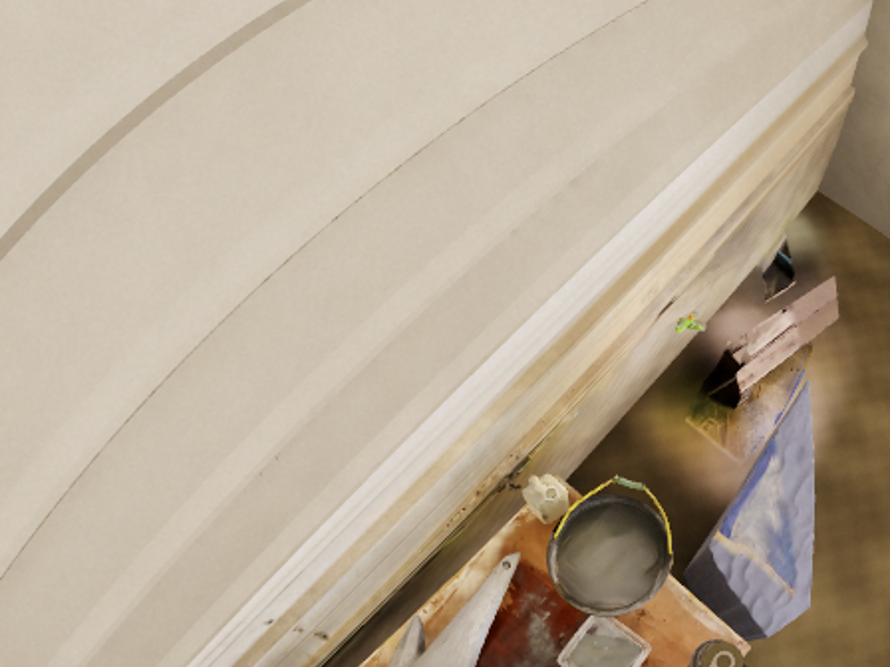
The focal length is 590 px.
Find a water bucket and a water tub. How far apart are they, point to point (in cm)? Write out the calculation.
Water bucket: at (598, 544), depth ≈ 136.1 cm
Water tub: at (610, 652), depth ≈ 137.7 cm
Difference across the image ≈ 29.0 cm
Depth difference = 137.7 - 136.1 = 1.6 cm
Distance = sqrt(difference across the image^2 + depth difference^2) = sqrt(29.0^2 + 1.6^2) = 29.0 cm
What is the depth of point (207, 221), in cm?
55.6
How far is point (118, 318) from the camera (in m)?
0.54
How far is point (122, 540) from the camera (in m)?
0.72
